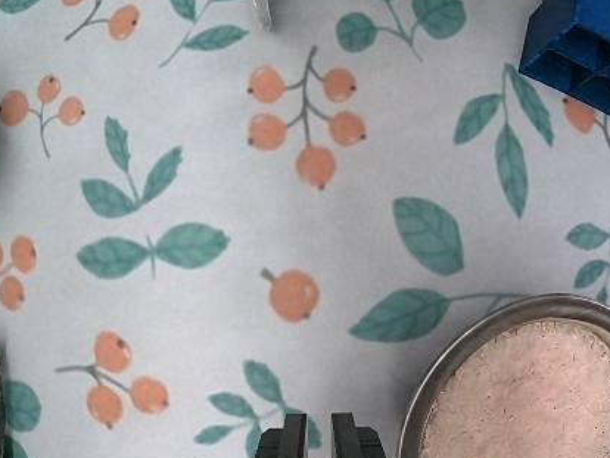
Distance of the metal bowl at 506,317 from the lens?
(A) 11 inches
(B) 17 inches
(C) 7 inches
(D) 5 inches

C

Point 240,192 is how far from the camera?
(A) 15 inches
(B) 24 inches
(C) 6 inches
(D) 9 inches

D

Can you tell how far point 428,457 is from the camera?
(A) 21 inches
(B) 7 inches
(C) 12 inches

B

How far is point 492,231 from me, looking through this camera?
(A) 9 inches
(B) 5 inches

A

